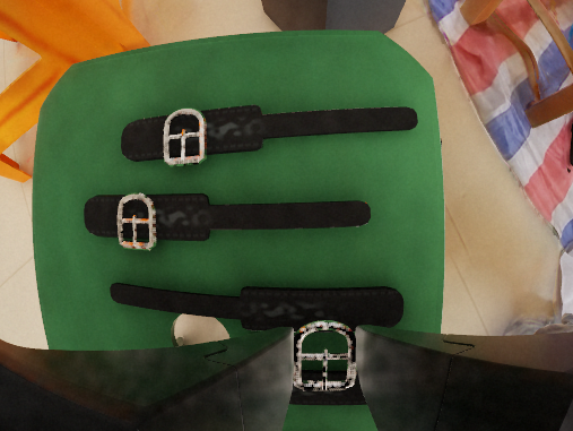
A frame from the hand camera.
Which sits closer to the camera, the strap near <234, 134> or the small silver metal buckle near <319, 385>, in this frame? The small silver metal buckle is nearer the lens.
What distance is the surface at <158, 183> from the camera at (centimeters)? Depth: 12.3 cm.
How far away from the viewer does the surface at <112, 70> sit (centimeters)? Approximately 12.4 cm.
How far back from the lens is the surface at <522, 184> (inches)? That's 14.2 in.
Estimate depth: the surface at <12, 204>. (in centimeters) I'd say 44.2 cm.
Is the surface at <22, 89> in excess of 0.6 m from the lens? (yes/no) No
